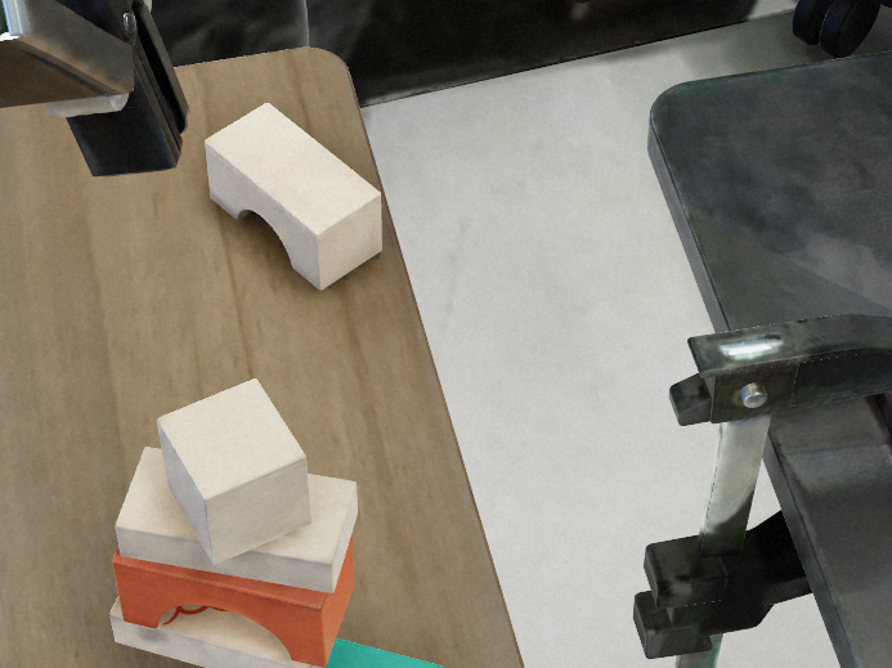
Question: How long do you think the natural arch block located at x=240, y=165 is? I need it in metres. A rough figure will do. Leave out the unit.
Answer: 0.07

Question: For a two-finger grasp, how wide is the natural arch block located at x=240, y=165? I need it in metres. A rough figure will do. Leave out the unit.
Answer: 0.03

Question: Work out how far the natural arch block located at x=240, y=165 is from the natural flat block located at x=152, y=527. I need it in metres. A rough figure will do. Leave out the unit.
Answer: 0.20

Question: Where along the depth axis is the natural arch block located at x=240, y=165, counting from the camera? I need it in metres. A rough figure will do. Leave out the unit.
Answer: 0.77

